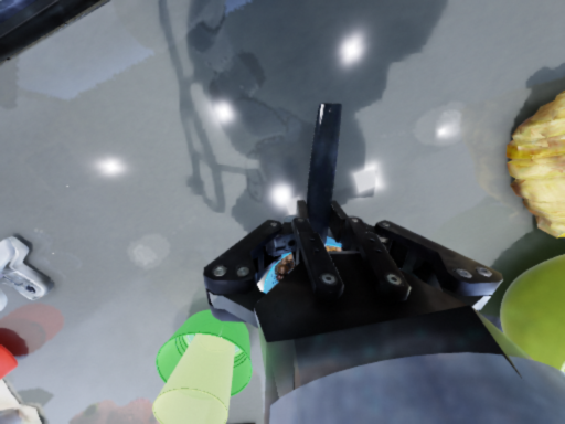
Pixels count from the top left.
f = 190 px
the surface at <547, 107>/the surface at <29, 275> closer to camera: The surface at <547, 107>
the surface at <355, 384>/the surface at <317, 203> closer to camera: The surface at <355, 384>
the surface at <515, 169>/the surface at <18, 410> closer to camera: The surface at <515, 169>
